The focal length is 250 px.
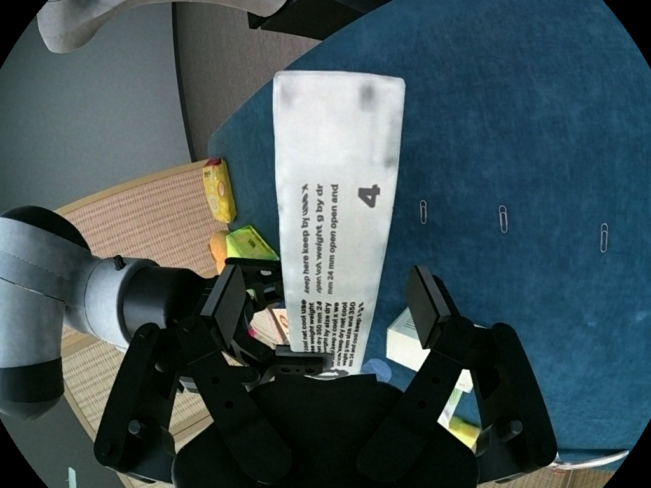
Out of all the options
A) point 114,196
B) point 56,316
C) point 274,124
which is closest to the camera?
point 274,124

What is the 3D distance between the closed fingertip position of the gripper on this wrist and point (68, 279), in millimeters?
222

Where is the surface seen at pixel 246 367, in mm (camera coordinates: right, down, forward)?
(-49, 77, 140)

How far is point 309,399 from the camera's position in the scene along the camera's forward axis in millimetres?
62

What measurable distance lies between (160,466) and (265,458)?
0.038m

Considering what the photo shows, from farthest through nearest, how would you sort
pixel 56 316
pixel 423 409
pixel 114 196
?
pixel 114 196 > pixel 56 316 > pixel 423 409

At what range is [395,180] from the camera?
9.9cm

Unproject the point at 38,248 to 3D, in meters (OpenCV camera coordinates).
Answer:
(-0.214, 0.004, 0.102)

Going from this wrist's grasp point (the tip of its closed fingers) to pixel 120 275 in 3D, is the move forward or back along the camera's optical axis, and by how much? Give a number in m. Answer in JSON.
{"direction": "forward", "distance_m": 0.029}

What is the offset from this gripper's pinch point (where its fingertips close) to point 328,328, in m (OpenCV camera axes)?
(0.002, 0.034, 0.011)

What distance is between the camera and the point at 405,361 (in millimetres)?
298

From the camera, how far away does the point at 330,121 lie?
0.086 m

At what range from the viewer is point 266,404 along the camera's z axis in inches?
2.37

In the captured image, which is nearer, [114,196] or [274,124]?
[274,124]

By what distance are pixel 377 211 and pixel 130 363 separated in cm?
11.4

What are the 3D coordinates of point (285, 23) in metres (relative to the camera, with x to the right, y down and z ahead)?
(-0.074, -0.409, 0.343)

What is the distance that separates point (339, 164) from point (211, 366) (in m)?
0.083

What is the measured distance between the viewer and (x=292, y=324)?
14.0 centimetres

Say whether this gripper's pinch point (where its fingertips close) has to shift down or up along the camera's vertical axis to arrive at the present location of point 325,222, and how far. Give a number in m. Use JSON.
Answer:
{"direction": "up", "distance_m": 0.024}

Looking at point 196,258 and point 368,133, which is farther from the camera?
point 196,258

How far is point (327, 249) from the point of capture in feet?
0.373

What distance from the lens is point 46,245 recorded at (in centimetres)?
10.9

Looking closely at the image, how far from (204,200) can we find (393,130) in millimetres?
1039

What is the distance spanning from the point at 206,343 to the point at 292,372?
3.76 inches

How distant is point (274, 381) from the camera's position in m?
0.068

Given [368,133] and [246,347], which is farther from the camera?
[246,347]

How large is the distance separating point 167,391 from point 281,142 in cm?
10.7
